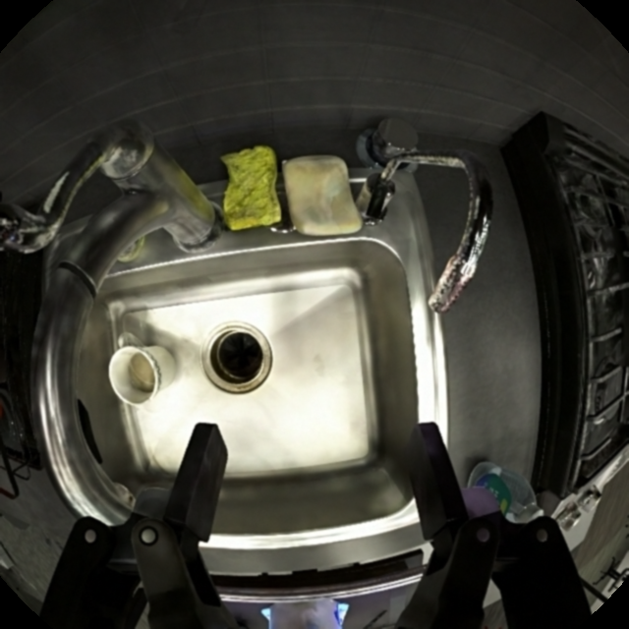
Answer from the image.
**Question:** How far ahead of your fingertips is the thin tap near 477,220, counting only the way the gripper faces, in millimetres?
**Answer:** 25 mm

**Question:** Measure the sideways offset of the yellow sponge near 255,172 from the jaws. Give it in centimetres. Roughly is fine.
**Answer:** Left by 7 cm

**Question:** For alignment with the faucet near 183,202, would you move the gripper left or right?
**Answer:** Left

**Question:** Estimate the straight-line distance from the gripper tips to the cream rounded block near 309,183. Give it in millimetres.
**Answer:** 255 mm

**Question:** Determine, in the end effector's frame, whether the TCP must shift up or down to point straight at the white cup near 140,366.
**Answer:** Down

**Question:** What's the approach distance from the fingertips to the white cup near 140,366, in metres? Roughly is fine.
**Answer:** 0.22 m

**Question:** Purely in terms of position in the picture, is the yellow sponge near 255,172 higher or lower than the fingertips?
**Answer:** Higher

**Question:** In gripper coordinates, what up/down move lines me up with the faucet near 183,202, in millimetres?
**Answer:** Up by 61 mm

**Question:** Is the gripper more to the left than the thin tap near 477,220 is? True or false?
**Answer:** True

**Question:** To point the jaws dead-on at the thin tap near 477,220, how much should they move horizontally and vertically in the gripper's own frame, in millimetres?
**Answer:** Right by 56 mm, up by 71 mm

